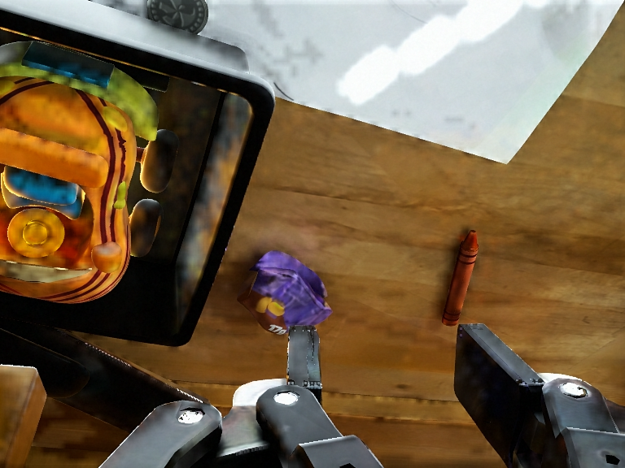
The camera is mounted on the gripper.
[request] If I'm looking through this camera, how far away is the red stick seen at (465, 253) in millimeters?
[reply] 357 millimeters
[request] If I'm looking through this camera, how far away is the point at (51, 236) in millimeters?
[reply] 255 millimeters
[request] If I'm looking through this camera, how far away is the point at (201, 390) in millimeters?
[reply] 441 millimeters
